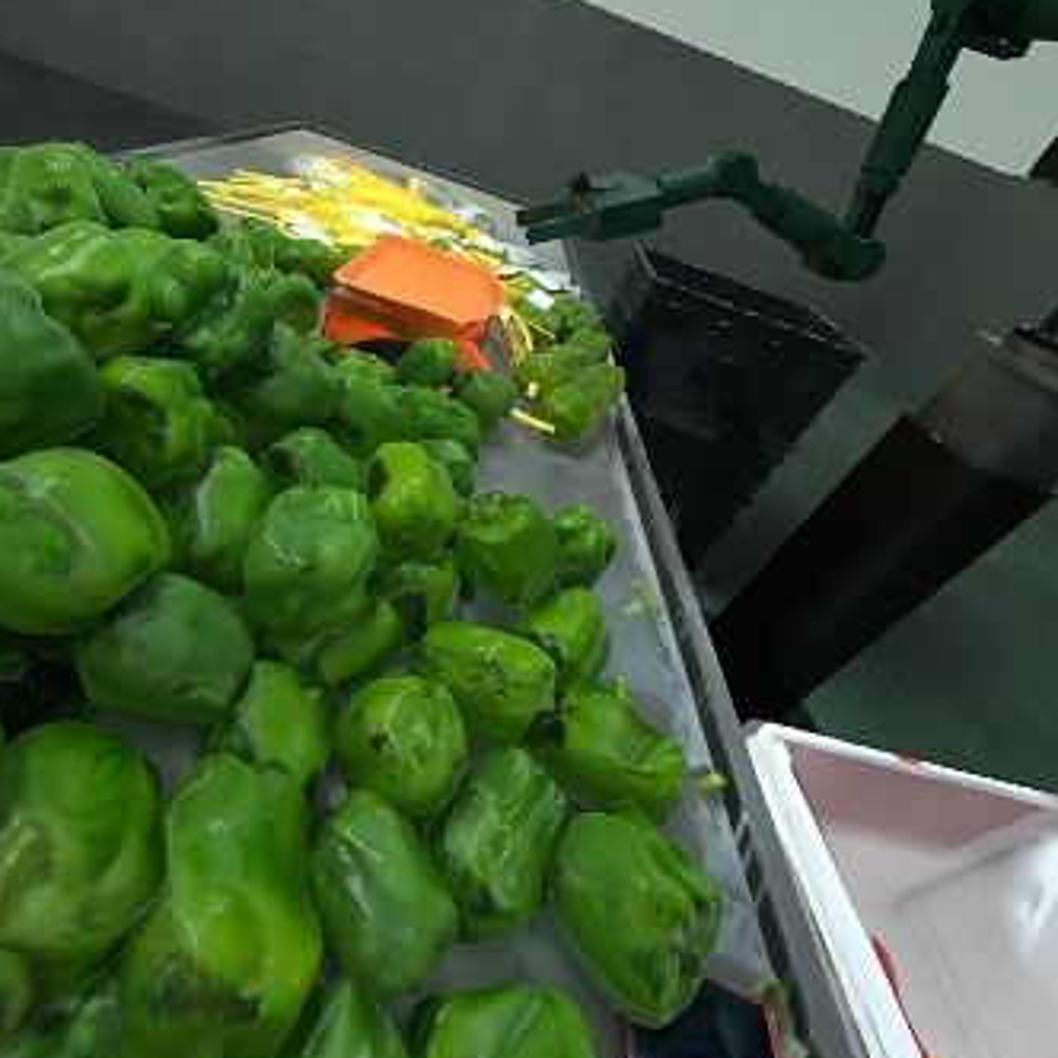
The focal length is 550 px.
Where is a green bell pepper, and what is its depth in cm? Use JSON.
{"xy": [527, 549], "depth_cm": 43.1}
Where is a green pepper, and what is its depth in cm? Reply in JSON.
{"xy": [103, 527], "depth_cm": 23.8}
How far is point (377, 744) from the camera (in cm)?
30.1
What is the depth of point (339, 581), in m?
0.334
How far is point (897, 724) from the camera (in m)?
1.713
